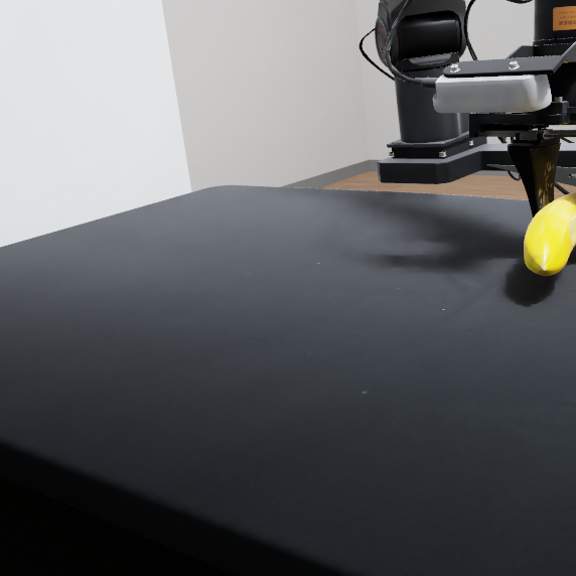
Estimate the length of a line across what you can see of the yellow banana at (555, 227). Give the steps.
Actual span ≈ 3.5 cm
Edges: (537, 213), (575, 244)
Span in pixels = √((575 - 537)² + (244 - 213)²) = 49 px
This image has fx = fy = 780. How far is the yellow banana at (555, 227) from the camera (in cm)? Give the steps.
Distance from the camera = focal length × actual span / span in pixels = 780 × 3.5 / 49 = 55.7 cm
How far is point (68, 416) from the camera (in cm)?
42.6
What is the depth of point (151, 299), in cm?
61.3
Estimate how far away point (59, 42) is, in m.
0.87
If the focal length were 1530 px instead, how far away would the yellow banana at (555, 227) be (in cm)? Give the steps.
Distance from the camera = focal length × actual span / span in pixels = 1530 × 3.5 / 49 = 109.3 cm
